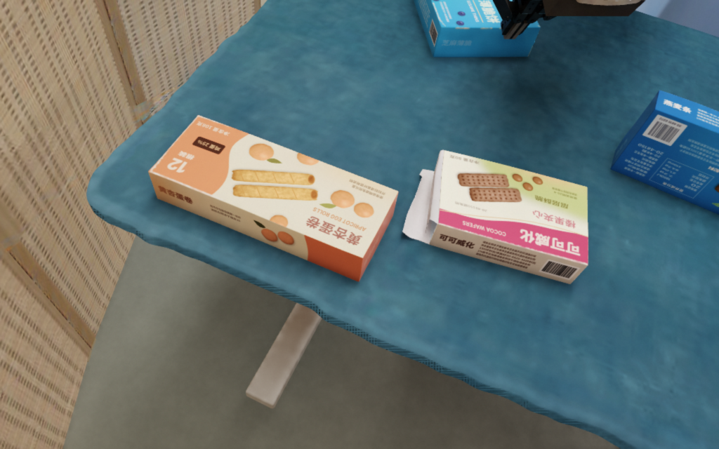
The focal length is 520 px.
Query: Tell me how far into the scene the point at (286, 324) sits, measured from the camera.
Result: 1242 millimeters
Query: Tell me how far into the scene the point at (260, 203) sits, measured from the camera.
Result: 499 millimeters
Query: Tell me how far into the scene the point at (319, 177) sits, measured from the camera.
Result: 525 millimeters
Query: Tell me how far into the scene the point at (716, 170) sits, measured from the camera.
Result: 577 millimeters
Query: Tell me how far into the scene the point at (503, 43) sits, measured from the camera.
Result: 724 millimeters
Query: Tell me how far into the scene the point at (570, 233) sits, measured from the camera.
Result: 524 millimeters
